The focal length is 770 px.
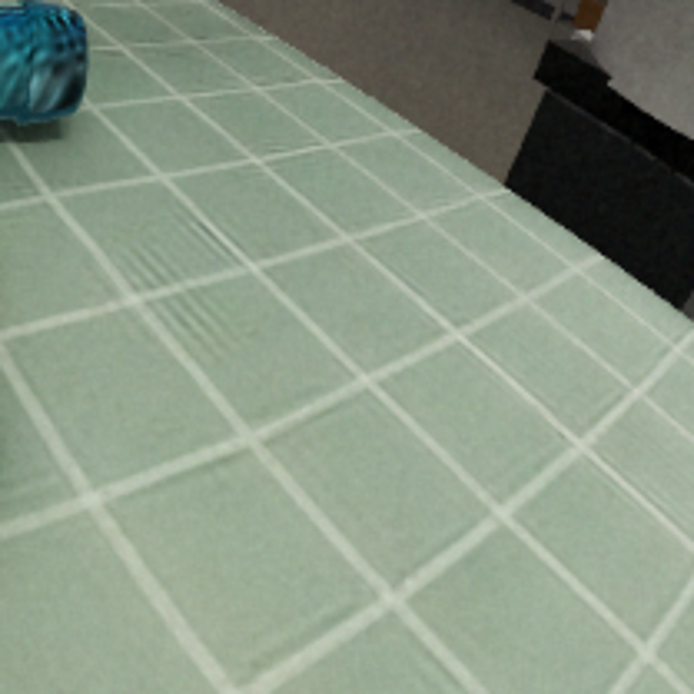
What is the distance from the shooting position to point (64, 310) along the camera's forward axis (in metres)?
0.177

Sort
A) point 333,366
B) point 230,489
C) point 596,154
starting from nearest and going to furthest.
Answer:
point 230,489 → point 333,366 → point 596,154

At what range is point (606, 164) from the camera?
428 millimetres

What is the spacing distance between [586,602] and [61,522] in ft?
0.372

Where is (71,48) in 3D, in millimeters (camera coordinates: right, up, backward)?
(-83, 90, -210)

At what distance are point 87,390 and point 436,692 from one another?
3.81 inches

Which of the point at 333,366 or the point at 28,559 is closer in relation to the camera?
the point at 28,559

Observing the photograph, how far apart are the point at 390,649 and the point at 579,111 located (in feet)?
1.220

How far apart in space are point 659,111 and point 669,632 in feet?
1.041

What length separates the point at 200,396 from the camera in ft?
0.567

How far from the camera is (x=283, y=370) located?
18.9 cm

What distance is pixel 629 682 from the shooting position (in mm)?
151

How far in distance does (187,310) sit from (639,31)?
1.128 feet

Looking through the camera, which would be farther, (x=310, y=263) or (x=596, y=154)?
(x=596, y=154)

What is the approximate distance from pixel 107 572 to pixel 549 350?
14.9cm

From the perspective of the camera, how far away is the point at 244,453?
0.542ft

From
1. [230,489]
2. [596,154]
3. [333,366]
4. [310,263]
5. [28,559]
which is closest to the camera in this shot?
[28,559]

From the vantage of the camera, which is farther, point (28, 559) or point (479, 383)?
point (479, 383)

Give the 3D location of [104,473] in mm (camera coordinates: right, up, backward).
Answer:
(-48, -26, -148)

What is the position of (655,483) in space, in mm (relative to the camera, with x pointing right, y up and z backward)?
(86, -40, -201)

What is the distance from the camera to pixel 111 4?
1.097ft

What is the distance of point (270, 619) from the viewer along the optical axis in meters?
0.138

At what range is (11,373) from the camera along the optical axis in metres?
0.157
